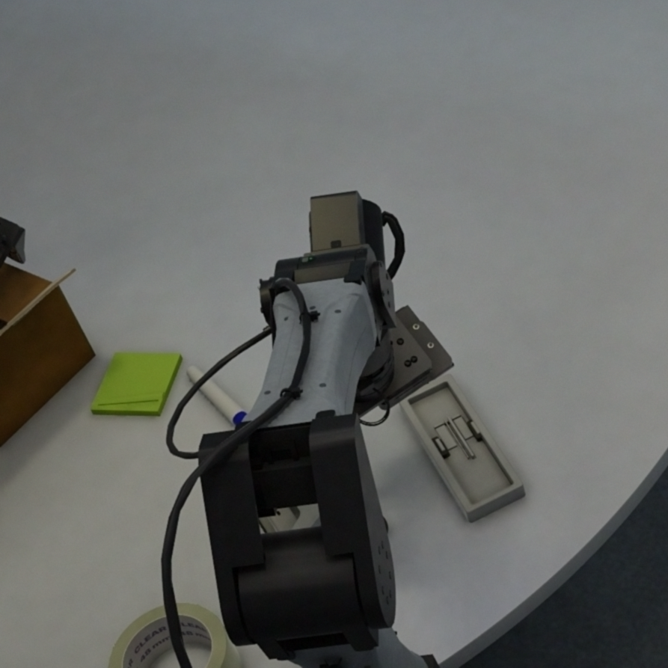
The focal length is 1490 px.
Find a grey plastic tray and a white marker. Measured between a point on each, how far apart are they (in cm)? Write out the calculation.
Grey plastic tray: at (440, 424), depth ~ 141.1 cm
White marker: at (227, 405), depth ~ 146.7 cm
Difference in the image plane ~ 21.2 cm
Depth difference = 146.7 - 141.1 = 5.6 cm
Straight-line distance = sqrt(difference in the image plane**2 + depth difference**2) = sqrt(21.2**2 + 5.6**2) = 21.9 cm
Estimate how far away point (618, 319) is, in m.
1.481
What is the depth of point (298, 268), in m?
1.031
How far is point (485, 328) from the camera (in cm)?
150.3
